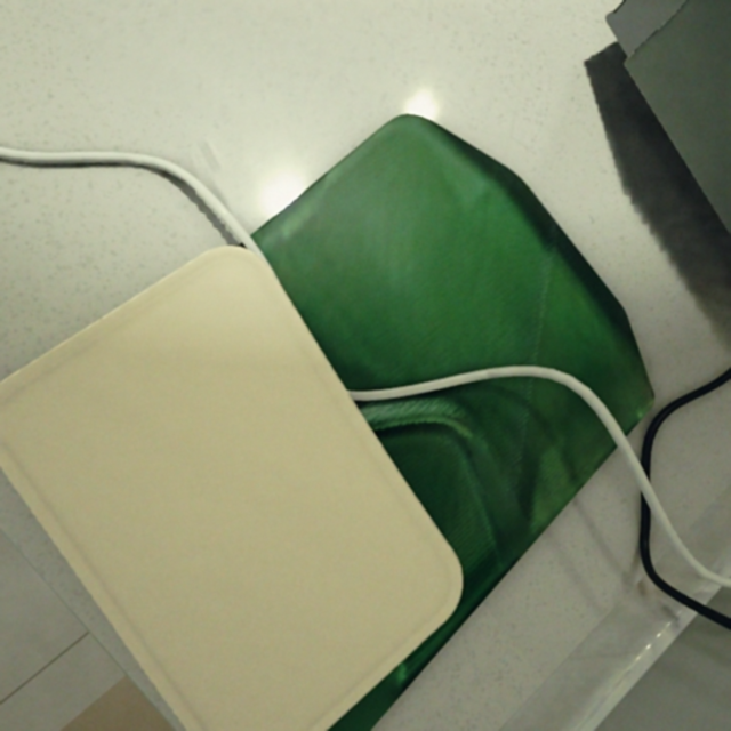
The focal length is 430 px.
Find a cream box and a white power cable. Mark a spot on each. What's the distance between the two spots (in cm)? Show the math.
Cream box: pixel (214, 597), depth: about 23.4 cm
White power cable: pixel (588, 395), depth: about 28.0 cm
Offset across the image: about 25.0 cm
Depth offset = 28.0 - 23.4 = 4.6 cm
Distance = sqrt(offset across the image^2 + depth offset^2) = sqrt(25.0^2 + 4.6^2) = 25.4 cm
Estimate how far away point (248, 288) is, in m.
0.246
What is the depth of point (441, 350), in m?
0.319
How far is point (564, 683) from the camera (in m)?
0.319
